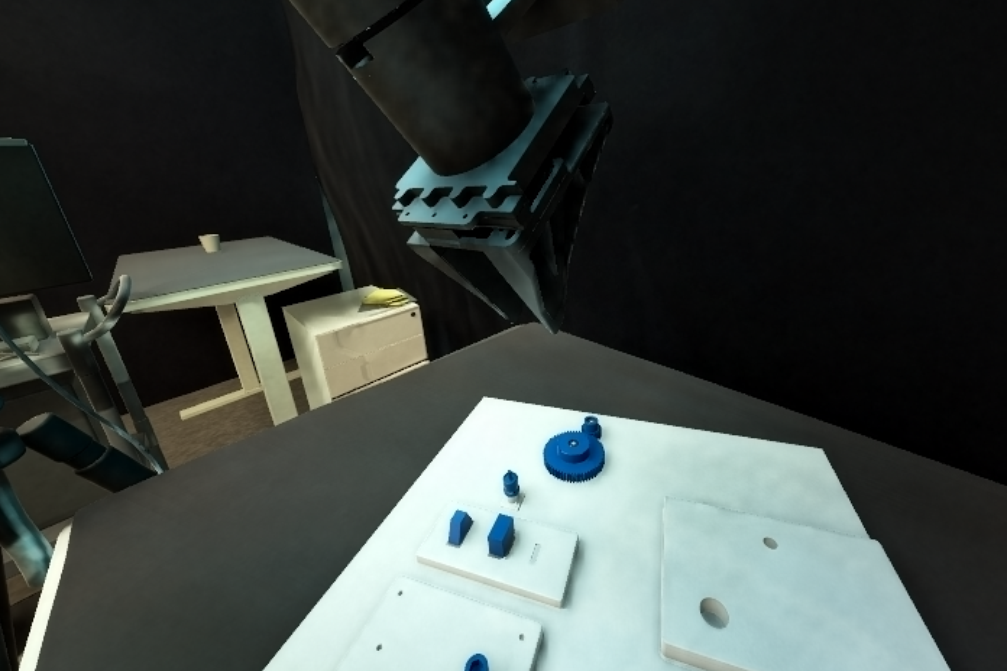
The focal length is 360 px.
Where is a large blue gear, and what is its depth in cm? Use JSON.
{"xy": [557, 450], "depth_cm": 36.7}
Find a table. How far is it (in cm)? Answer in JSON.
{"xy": [255, 271], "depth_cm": 128.7}
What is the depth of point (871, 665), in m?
0.202
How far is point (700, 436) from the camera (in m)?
0.398
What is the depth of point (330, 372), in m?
1.344
